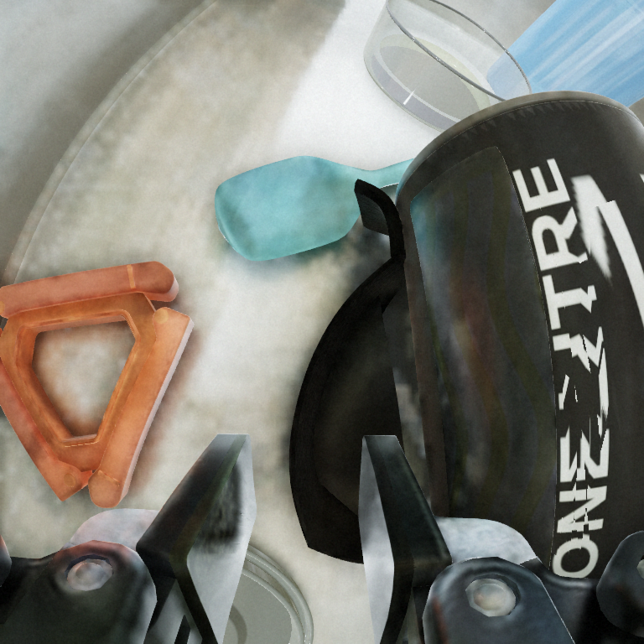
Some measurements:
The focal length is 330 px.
Need depth of the teal utensil at (x=256, y=212) from the camera.
About 0.116 metres.
I wonder if point (x=251, y=475) is further away from the camera than point (x=222, y=225). Answer yes or no.
No.
How far does the camera sit from point (x=2, y=391)?
About 0.069 metres.
The orange triangular stand at (x=41, y=428) to point (x=610, y=232), how far?
About 0.159 metres.
Say the depth of the orange triangular stand at (x=41, y=428).
About 0.075 metres.
Estimate the true distance between point (x=222, y=225) and the teal utensil at (x=256, y=212).
About 0.018 metres.
Which is nearer to us in this shot, point (x=353, y=187) or point (x=610, y=232)?
Point (x=610, y=232).
Please estimate how far point (x=251, y=475) lies from point (x=392, y=232).
About 0.076 metres.
